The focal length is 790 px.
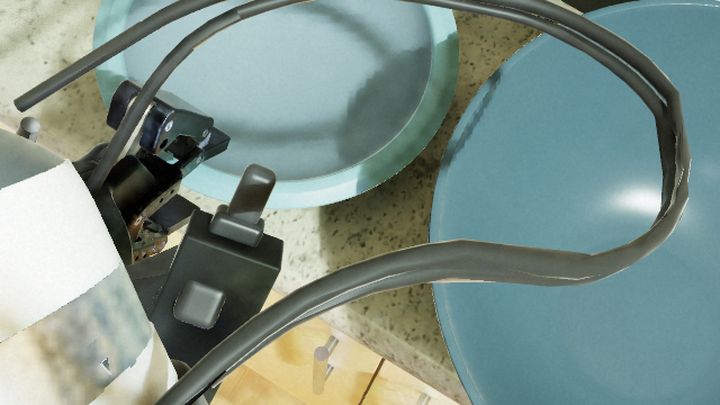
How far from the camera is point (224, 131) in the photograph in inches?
19.69

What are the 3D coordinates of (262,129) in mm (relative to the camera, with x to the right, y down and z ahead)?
(-63, -47, 509)

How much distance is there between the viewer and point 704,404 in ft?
1.529

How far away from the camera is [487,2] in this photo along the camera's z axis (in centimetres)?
30.6

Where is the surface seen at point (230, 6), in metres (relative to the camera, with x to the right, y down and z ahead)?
(-0.087, -0.132, 0.533)

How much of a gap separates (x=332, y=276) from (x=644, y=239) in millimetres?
111

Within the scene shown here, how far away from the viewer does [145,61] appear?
1.613 feet

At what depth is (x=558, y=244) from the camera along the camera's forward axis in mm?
496

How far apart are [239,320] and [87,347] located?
0.382ft

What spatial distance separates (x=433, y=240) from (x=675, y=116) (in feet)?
0.408

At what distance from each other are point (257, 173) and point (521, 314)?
261mm

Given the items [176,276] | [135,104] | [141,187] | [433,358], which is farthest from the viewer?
[433,358]

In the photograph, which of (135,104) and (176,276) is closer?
(176,276)

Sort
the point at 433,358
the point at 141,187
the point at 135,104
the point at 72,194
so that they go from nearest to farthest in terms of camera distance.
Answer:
the point at 72,194 → the point at 135,104 → the point at 141,187 → the point at 433,358

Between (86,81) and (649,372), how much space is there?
0.402 metres

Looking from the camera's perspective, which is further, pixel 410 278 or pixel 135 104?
pixel 135 104

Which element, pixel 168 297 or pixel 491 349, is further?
pixel 491 349

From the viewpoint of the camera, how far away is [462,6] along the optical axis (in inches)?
12.01

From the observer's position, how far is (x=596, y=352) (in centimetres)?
47.6

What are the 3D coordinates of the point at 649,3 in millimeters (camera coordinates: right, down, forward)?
(155, -106, 424)

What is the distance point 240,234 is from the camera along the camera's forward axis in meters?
0.265

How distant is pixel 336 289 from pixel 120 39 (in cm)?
15.5

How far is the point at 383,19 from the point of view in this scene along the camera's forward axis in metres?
0.529
